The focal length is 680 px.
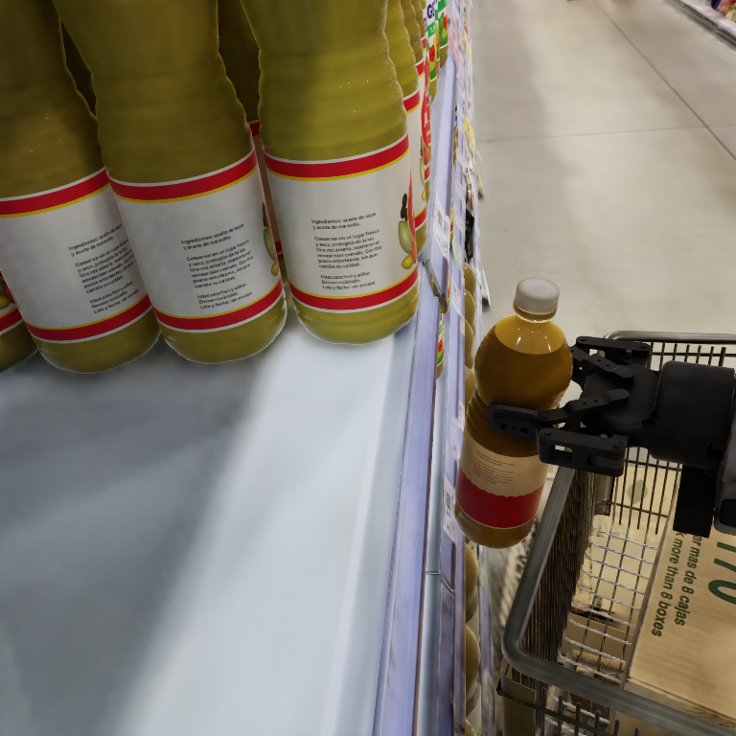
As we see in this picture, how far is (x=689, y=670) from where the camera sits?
0.604 m

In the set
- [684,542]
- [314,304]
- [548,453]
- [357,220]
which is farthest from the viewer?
[684,542]

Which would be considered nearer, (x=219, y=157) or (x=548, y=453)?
(x=219, y=157)

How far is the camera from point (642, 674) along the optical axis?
0.604 metres

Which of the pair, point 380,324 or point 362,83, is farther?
point 380,324

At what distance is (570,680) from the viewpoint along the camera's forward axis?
523 millimetres

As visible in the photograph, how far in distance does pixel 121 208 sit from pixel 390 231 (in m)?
0.142

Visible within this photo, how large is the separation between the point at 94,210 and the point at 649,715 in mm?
500

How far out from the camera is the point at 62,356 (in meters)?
0.398

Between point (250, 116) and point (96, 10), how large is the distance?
12.0 centimetres

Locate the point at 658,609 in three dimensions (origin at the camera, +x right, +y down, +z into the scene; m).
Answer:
(0.279, 0.231, 0.654)

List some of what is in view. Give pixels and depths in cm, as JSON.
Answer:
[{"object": "yellow oil bottle", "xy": [527, 353], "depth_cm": 50.3}, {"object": "metal shopping cart", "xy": [588, 496], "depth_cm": 96.0}]

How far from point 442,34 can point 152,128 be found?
0.689 meters

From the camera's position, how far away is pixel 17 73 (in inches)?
12.53

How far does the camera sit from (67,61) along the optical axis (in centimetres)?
38.6

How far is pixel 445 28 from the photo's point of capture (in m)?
0.898

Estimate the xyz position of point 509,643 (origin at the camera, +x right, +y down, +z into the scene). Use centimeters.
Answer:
(11.6, 22.5, 55.8)

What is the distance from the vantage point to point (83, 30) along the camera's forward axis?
30.1 cm
